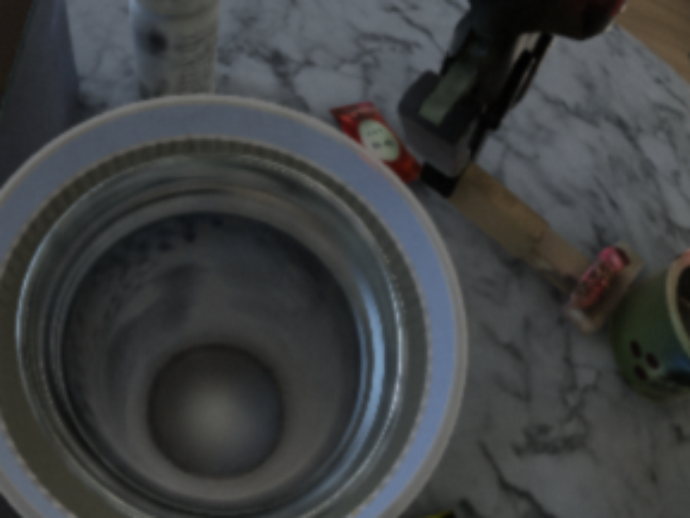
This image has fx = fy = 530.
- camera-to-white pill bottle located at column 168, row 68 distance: 27 cm
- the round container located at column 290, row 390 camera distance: 23 cm
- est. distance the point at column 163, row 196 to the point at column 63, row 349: 5 cm
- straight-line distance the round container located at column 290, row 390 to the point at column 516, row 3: 18 cm
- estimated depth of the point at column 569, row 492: 26 cm
